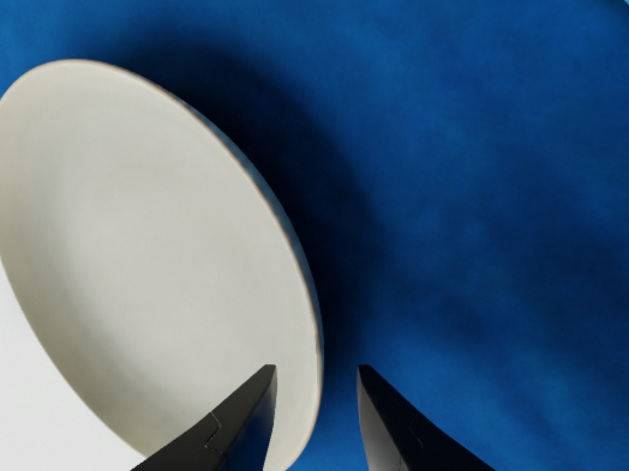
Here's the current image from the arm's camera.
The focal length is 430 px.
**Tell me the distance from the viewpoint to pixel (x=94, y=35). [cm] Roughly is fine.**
Roughly 18 cm.

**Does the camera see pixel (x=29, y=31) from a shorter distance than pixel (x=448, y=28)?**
no

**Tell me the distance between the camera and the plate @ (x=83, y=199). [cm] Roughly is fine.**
Estimated at 22 cm.

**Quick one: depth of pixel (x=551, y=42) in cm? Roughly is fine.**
The depth is 11 cm.

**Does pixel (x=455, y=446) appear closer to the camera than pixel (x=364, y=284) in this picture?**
yes

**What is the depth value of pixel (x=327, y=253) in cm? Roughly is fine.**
Estimated at 16 cm.

